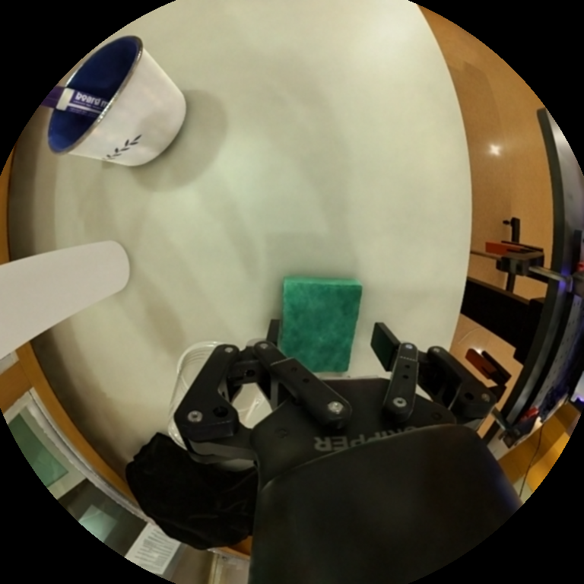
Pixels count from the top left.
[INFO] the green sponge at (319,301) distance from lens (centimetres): 16
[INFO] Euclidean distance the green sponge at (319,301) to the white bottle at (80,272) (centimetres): 18
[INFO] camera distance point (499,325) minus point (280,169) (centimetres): 10
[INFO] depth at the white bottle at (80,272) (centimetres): 10
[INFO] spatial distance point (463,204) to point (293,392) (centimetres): 22
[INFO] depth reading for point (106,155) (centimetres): 9
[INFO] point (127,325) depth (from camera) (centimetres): 19
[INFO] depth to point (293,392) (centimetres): 8
